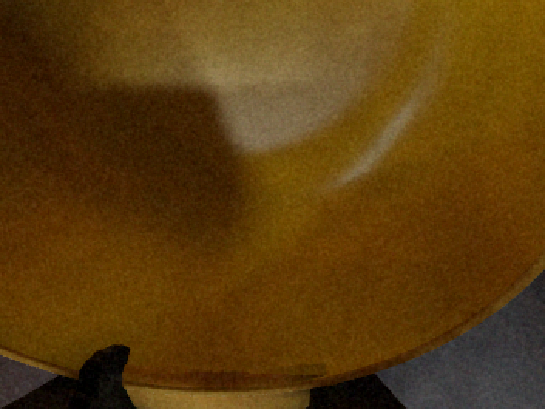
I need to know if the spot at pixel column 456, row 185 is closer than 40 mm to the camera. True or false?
false
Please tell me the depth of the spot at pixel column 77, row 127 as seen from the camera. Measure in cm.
7.7
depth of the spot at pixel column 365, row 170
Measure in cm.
7.8
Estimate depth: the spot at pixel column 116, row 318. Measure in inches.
2.8
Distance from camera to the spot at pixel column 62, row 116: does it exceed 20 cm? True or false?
false
